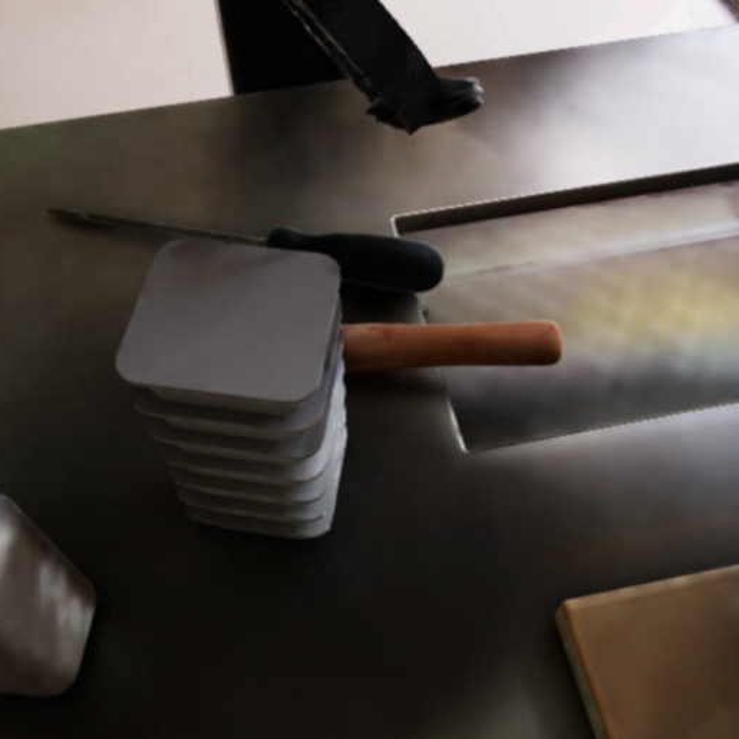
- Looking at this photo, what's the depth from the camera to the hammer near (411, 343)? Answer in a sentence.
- From the lens, the hammer near (411, 343) is about 41.4 centimeters away.
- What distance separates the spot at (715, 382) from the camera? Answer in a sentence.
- The camera is separated from the spot at (715, 382) by 46.7 centimeters.
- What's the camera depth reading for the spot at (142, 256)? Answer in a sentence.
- By my estimate, the spot at (142, 256) is 48.2 centimeters from the camera.
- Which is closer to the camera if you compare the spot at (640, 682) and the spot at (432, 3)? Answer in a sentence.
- Of the two, the spot at (640, 682) and the spot at (432, 3), the one nearest the camera is the spot at (640, 682).
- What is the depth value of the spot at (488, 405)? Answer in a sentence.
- The spot at (488, 405) appears at a camera distance of 45.5 centimeters.
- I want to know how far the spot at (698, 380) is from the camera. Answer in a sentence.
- From where the picture was taken, the spot at (698, 380) is about 46.7 centimeters away.
